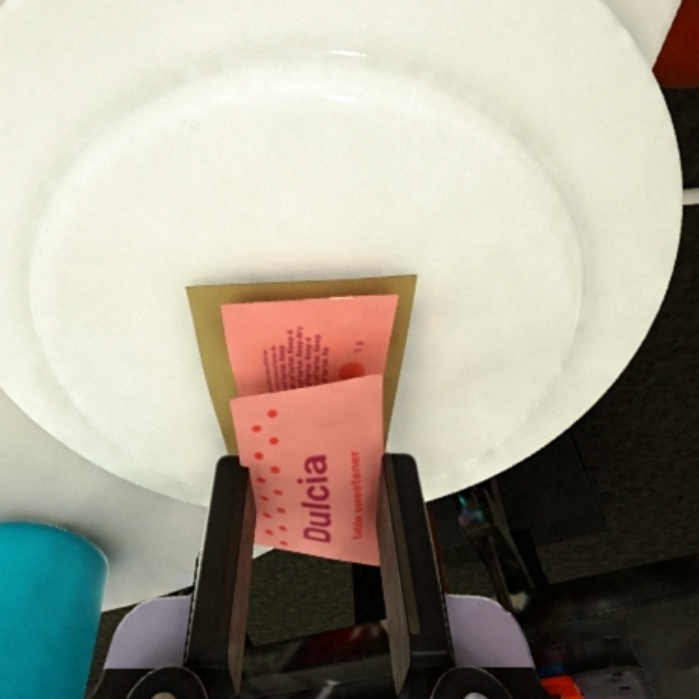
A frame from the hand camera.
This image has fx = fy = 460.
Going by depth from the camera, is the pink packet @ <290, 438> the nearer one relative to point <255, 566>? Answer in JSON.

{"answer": true}

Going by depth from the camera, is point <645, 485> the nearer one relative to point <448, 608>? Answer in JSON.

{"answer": false}

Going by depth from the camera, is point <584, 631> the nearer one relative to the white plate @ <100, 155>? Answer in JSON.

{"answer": false}

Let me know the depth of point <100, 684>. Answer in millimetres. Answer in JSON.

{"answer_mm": 72}

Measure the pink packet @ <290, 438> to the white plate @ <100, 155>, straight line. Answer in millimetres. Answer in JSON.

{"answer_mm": 66}

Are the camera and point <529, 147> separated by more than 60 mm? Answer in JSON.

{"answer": true}

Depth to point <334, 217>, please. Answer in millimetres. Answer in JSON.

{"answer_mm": 91}

